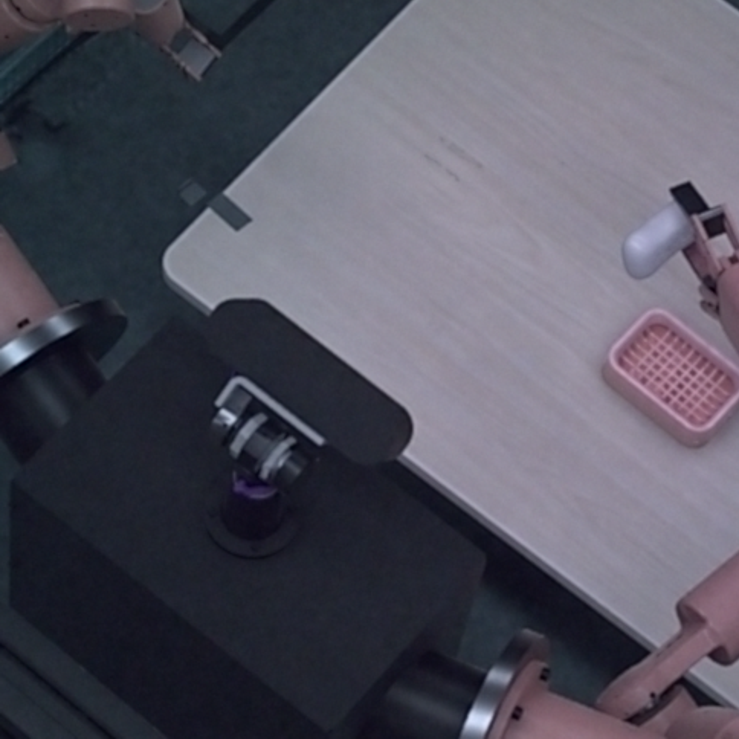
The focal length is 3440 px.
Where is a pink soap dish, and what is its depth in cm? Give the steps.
Position in the image: (666, 377)
Endpoints: (623, 336), (728, 421)
Size in the image = √((728 - 623)² + (421 - 336)²) = 135 px
Actual size ≈ 12.5 cm
Depth = focal length · actual size / size in the image = 3440 · 12.5 / 135 = 318.5 cm
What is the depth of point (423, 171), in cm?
325.8
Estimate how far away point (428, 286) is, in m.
3.201
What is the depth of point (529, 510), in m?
3.108
